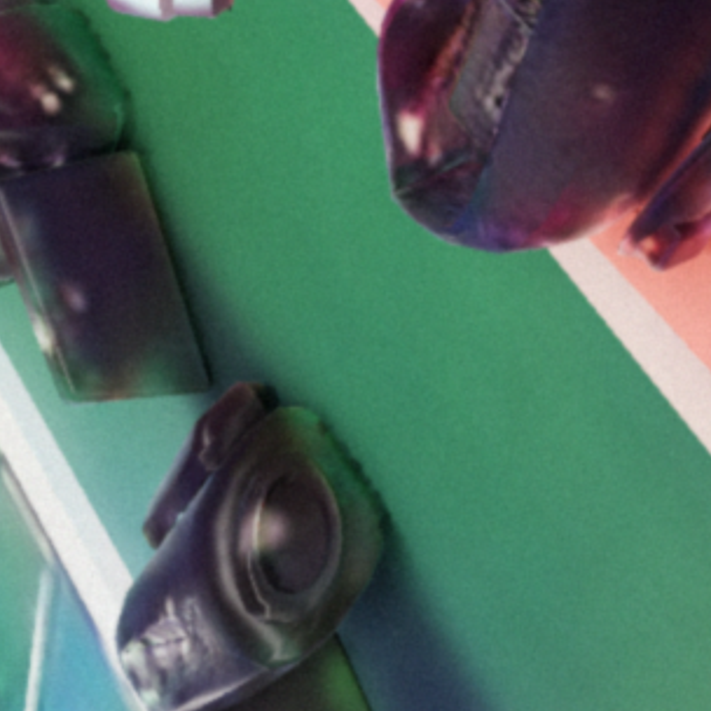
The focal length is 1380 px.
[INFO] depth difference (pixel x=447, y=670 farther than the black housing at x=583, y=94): 215 millimetres
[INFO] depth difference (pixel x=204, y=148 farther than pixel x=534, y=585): 66 millimetres
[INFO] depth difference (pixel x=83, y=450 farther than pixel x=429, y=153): 367 millimetres
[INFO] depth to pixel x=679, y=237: 238 millimetres
